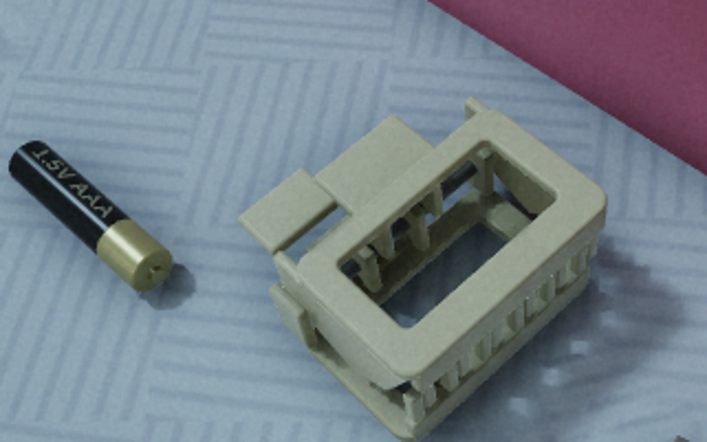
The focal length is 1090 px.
Can you estimate how far the spot at (562,289) is from the spot at (95,196) (centimeters)? Tell me briefly. Answer: About 10 centimetres apart.
At what distance from the camera does the spot at (333,357) appear (centimeters)? Answer in a sentence. Answer: Its depth is about 21 centimetres.
Which has more distance from the camera: the spot at (95,196) or the spot at (584,247)? Answer in a sentence. Answer: The more distant is the spot at (95,196).
What is the distance between the camera and the spot at (64,166) (centimeters)? Tell me briefly. Answer: 23 centimetres from the camera.
Work out how far the spot at (333,357) is from the spot at (468,203). I need it in centimeters. Tell me briefly. Answer: Looks like 4 centimetres.
Tell me how far into the scene the spot at (668,124) sits, measured from the camera. I need it in centimeters. Answer in a sentence. Answer: Its depth is about 22 centimetres.
Depth to the spot at (468,203), please. I need it in centimeters. Tell me briefly. Answer: About 22 centimetres from the camera.
If I'm looking through this camera, how far away is the spot at (562,289) (centimeters)? Answer in a sentence. Answer: That's 20 centimetres.
